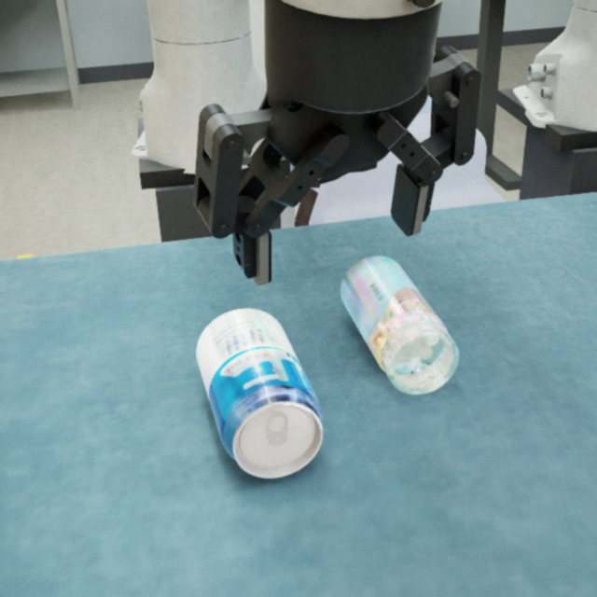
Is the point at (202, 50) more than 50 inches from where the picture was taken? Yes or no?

No

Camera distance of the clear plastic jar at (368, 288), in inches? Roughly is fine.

25 inches or so.

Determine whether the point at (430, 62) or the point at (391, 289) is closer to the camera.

The point at (430, 62), by the look of it.

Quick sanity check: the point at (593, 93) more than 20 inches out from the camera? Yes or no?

Yes

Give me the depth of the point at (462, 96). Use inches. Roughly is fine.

Estimated at 16 inches.

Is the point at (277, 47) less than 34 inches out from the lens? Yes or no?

Yes

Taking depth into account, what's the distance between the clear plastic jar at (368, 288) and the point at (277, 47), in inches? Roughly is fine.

~12 inches

